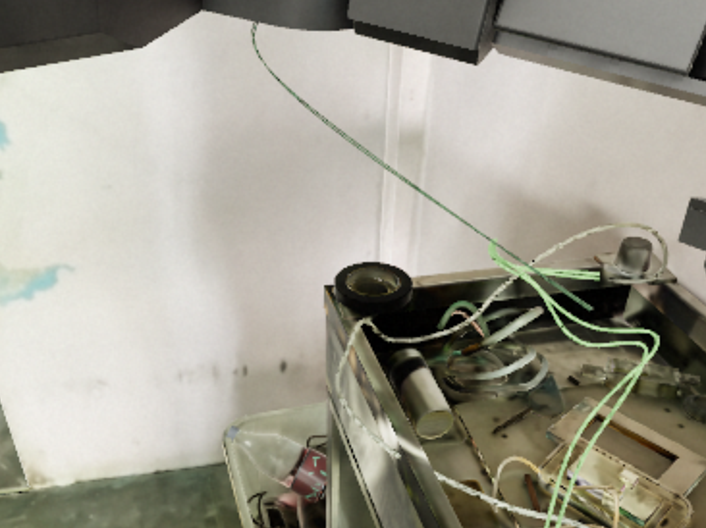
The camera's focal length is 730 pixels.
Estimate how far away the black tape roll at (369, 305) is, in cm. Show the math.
True size ~ 7.2 cm
Opposite edges: (334, 288), (412, 288)
Apparent size = 412 - 334 = 78 px
Distance = focal length * true size / apparent size = 730 * 7.2 / 78 = 67.4 cm
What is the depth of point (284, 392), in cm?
175.0
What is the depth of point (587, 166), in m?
0.876
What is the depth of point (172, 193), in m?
1.420
